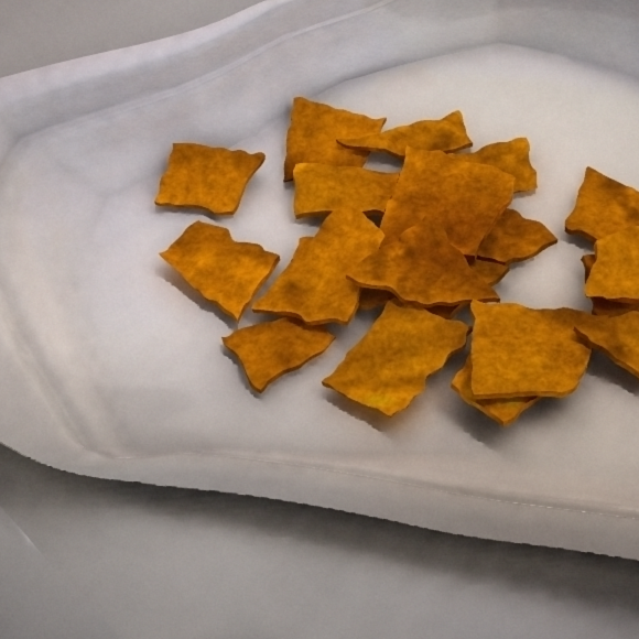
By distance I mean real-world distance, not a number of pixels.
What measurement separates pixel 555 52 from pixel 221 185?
0.089 metres

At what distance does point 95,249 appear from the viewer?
0.329 meters

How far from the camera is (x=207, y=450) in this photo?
29.0cm

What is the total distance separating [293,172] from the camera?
0.331 meters

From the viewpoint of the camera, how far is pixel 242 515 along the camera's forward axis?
0.286m

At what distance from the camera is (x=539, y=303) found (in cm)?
30.5

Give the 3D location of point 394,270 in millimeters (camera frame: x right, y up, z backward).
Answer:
(16, 10, -304)

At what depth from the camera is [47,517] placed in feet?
0.950

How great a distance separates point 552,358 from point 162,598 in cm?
8.9

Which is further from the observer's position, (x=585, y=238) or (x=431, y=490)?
(x=585, y=238)

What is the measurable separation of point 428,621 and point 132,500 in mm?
65

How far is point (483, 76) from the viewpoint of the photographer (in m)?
0.351

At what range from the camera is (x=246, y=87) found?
34.3 cm

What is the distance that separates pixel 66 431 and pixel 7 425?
0.012 m

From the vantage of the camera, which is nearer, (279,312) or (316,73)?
(279,312)

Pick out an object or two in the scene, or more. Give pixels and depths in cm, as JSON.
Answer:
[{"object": "corn chip", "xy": [227, 182], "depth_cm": 33.2}]

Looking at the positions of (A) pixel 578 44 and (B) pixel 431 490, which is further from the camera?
(A) pixel 578 44

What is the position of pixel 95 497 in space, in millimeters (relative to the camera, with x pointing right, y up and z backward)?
(-45, -36, -291)
